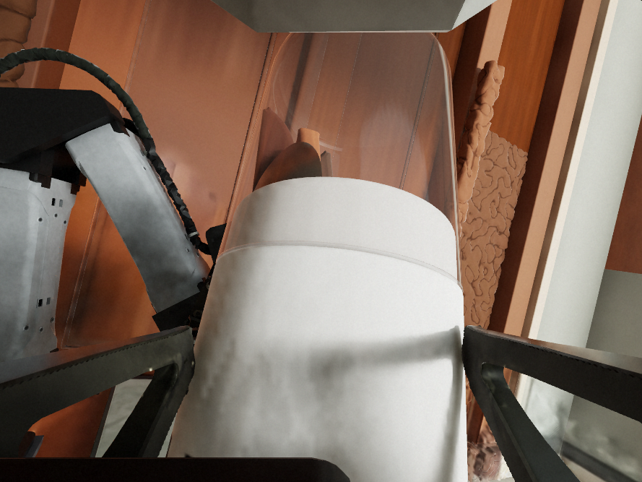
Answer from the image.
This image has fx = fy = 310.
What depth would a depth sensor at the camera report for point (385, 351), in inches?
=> 3.3
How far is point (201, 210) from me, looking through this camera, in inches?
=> 27.7
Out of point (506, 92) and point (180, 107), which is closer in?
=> point (180, 107)
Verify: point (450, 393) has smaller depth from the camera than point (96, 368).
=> No
